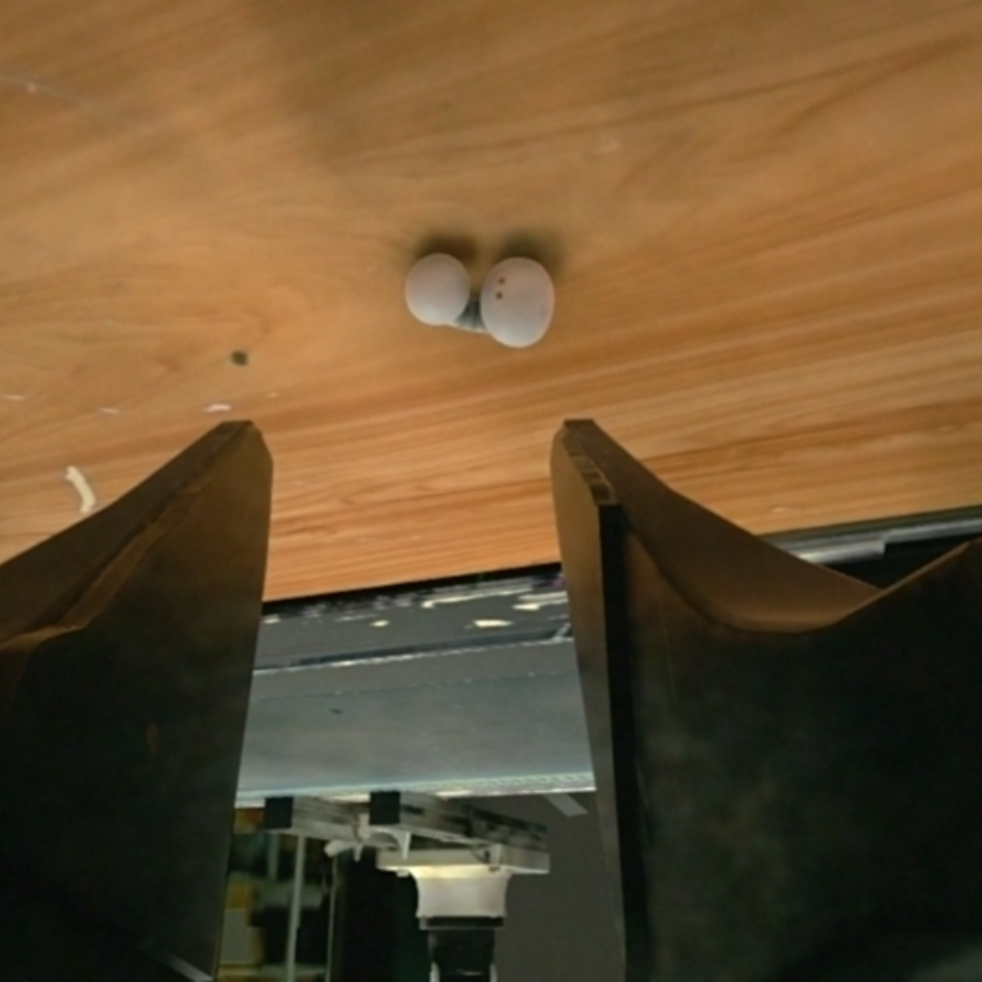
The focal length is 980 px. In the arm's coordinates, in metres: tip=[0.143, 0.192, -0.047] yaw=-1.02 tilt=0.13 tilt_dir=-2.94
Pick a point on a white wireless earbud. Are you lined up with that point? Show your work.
White wireless earbud: at (431, 301)
Spot straight below the gripper: (411, 175)
Offset right in the image ≈ 0.002 m
Offset up in the image ≈ -0.020 m
Image right, in the arm's axes = (cos(yaw), sin(yaw)) = (cos(-1.02), sin(-1.02)) = (0.523, -0.852)
Image up, in the arm's axes = (-sin(yaw), cos(yaw)) = (0.852, 0.523)
Move = offset right × image right + offset up × image up = 0.002 × (0.523, -0.852) + (-0.020) × (0.852, 0.523) = (-0.016, -0.012) m
Goal = tip + move = (0.143, 0.192) + (-0.016, -0.012) = (0.127, 0.180) m
Length of the move = √((-0.016)² + (-0.012)²) = 0.02000 m
Lined up (within 0.02 m)? 0.02000 ≥ 0.02, so no
